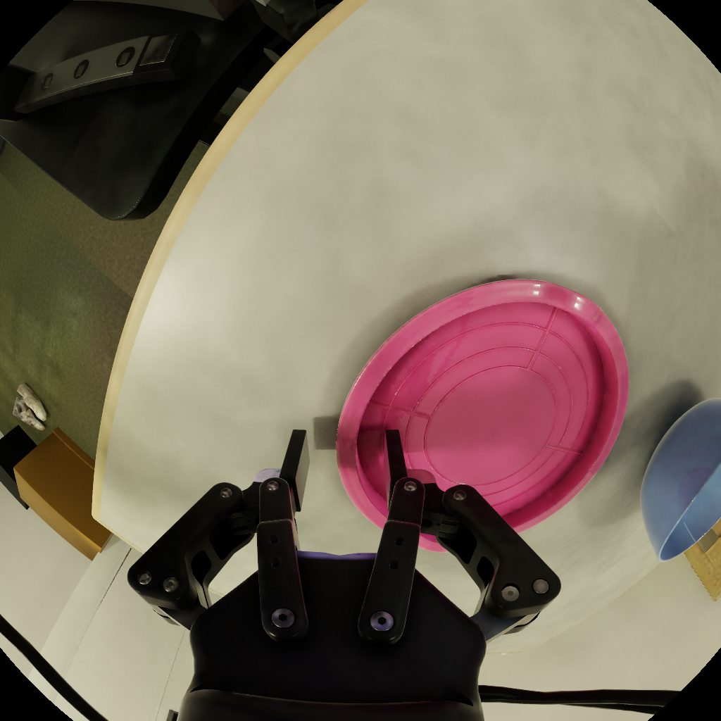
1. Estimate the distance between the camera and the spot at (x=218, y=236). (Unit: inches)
Maybe 5.2 in.
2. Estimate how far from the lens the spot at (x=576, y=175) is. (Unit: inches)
Around 4.5 in.
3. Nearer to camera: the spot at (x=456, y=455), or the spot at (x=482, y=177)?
The spot at (x=482, y=177) is the nearer one.
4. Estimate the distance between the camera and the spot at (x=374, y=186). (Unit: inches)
About 4.9 in from the camera.
